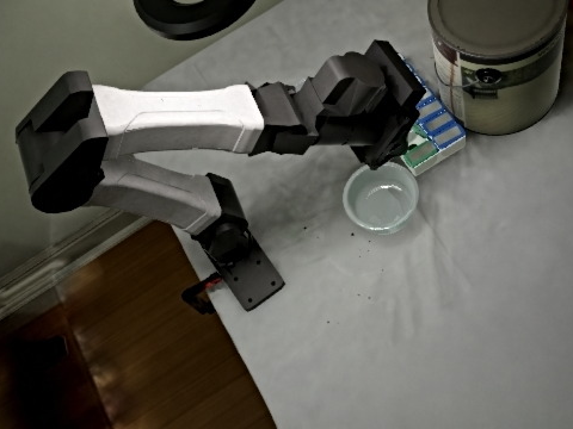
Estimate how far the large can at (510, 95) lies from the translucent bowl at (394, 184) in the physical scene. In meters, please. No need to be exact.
0.20 meters

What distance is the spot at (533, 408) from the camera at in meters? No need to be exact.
0.91 meters

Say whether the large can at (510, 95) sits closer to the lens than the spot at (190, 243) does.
yes

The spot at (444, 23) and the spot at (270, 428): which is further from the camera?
the spot at (270, 428)

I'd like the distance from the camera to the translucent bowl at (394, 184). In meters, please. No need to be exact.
1.08 meters

